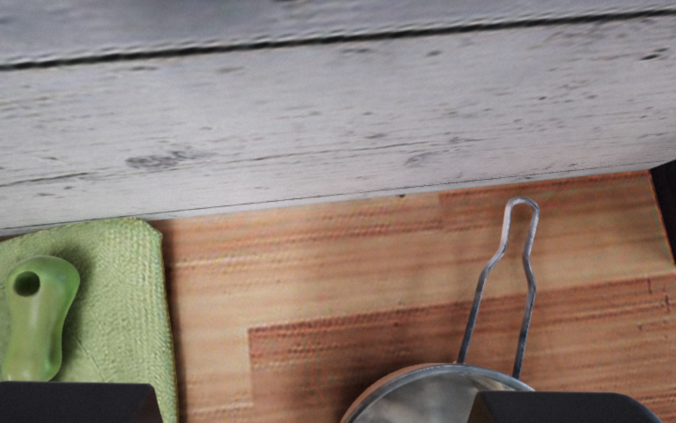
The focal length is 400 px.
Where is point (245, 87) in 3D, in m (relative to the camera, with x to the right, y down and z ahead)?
(-0.017, -0.023, 0.074)

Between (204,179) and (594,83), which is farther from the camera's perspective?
(204,179)

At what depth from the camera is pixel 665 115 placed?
11.5 cm

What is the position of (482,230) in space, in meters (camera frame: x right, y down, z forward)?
(0.065, 0.009, 0.181)

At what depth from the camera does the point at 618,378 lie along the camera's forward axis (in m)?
0.171

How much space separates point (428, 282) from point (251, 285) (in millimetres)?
77

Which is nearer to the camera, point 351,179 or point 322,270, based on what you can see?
point 351,179

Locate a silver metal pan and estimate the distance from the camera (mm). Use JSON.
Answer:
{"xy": [439, 402], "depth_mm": 166}

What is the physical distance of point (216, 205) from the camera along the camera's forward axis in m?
0.163

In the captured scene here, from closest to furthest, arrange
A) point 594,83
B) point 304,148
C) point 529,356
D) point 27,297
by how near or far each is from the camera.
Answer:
point 594,83 → point 304,148 → point 27,297 → point 529,356

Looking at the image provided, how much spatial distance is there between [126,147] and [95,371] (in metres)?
0.110

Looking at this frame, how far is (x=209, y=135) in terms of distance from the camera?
93mm

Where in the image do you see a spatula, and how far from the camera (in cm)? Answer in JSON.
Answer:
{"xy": [44, 282], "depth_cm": 14.6}

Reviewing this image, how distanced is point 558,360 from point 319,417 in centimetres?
10.4

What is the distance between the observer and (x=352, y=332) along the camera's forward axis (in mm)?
171

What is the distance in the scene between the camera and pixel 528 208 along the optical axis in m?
0.184

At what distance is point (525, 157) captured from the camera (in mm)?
143

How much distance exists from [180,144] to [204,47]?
0.041 meters

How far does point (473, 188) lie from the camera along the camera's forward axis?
0.185m
